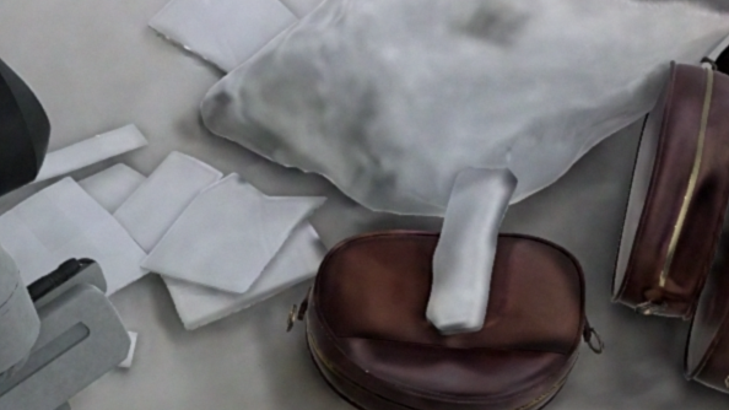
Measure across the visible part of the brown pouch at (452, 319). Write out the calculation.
Real size ~ 22.6 cm
Edges: (332, 389), (569, 251)
Size in the image = sqrt((569 - 332)**2 + (389 - 251)**2) = 274 px
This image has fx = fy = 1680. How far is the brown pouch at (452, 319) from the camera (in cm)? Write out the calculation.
Distance = focal length * real size / size in the image = 1680 * 22.6 / 274 = 138.6 cm
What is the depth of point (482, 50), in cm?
144.2
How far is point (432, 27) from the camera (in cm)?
145.4
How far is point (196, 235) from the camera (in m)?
1.462
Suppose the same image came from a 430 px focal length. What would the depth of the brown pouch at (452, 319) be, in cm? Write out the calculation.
Distance = focal length * real size / size in the image = 430 * 22.6 / 274 = 35.5 cm
